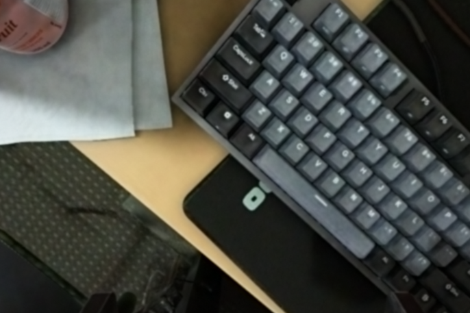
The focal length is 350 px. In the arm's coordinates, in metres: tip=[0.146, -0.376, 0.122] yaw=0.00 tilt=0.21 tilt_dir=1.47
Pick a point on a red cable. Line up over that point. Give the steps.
Red cable: at (451, 24)
Spot straight below the gripper: (242, 202)
Error right in the picture ≈ 0.160 m
Error up in the picture ≈ 0.139 m
Picture right, in the arm's axes = (cos(yaw), sin(yaw)) = (cos(0.00), sin(0.00)) = (1.000, 0.000)
Picture up, in the arm's axes = (-sin(yaw), cos(yaw)) = (0.000, 1.000)
Move = error right × picture right + error up × picture up = 0.160 × (1.000, 0.000) + 0.139 × (0.000, 1.000) = (0.160, 0.139) m
New position = tip + move = (0.146, -0.376) + (0.160, 0.139) = (0.306, -0.237) m
Distance to move = √(0.160² + 0.139²) = 0.212 m
Lined up before moving (within 0.02 m)? 0.212 ≥ 0.02, so no
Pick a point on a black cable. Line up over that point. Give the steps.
Black cable: at (407, 14)
Spot straight below the gripper: (242, 202)
Error right in the picture ≈ 0.125 m
Error up in the picture ≈ 0.147 m
Picture right, in the arm's axes = (cos(yaw), sin(yaw)) = (cos(0.00), sin(0.00)) = (1.000, 0.000)
Picture up, in the arm's axes = (-sin(yaw), cos(yaw)) = (0.000, 1.000)
Move = error right × picture right + error up × picture up = 0.125 × (1.000, 0.000) + 0.147 × (0.000, 1.000) = (0.125, 0.147) m
New position = tip + move = (0.146, -0.376) + (0.125, 0.147) = (0.271, -0.229) m
Distance to move = √(0.125² + 0.147²) = 0.193 m
Lined up before moving (within 0.02 m)? 0.193 ≥ 0.02, so no
